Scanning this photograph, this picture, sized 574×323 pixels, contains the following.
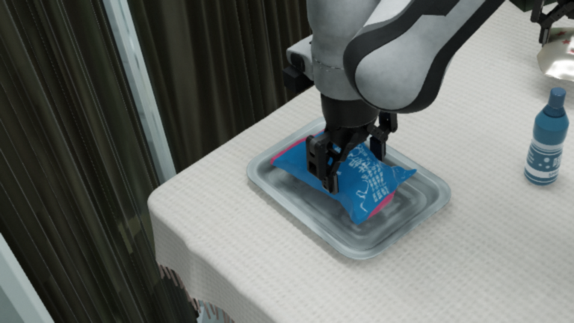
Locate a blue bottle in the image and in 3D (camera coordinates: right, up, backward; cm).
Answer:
[539,172], at (35.0, -1.5, -93.1)

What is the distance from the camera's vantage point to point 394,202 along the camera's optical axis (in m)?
0.956

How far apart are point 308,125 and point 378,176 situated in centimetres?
20.5

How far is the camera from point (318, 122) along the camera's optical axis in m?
1.073

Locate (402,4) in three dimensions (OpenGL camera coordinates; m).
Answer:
(0.113, 0.154, -0.660)

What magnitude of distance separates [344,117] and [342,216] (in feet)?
0.601

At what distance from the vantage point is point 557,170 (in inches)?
36.75

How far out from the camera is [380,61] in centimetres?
63.0

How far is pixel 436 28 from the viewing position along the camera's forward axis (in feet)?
1.958

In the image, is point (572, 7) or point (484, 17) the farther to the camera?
point (572, 7)

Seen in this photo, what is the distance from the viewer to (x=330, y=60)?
763mm

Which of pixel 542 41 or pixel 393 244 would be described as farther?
pixel 542 41

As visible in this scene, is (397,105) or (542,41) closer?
(397,105)

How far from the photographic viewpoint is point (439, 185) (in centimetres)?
94.6

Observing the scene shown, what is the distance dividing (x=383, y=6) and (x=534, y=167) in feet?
1.283

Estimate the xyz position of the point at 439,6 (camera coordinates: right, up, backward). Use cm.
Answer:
(13.2, 13.5, -58.4)

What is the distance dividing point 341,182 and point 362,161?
0.129 ft

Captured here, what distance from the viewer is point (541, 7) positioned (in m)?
1.062
